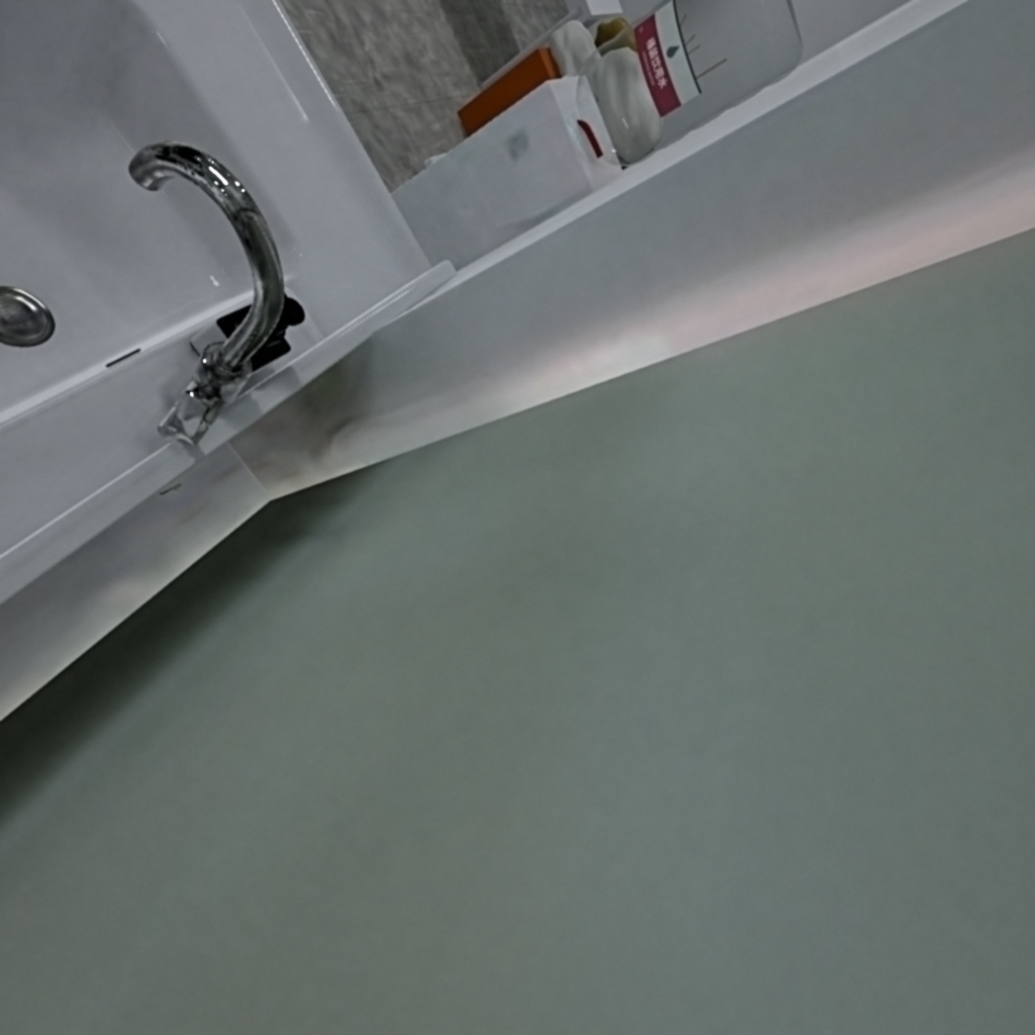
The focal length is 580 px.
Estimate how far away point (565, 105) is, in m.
1.441
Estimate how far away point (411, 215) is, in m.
1.709
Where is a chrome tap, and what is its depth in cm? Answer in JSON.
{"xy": [172, 160], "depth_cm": 39.9}
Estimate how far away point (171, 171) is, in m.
0.406
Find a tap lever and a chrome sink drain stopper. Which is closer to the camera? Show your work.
Tap lever: at (189, 404), depth ≈ 49.0 cm
Chrome sink drain stopper: at (28, 318), depth ≈ 62.5 cm
Depths: 49.0 < 62.5
Answer: tap lever
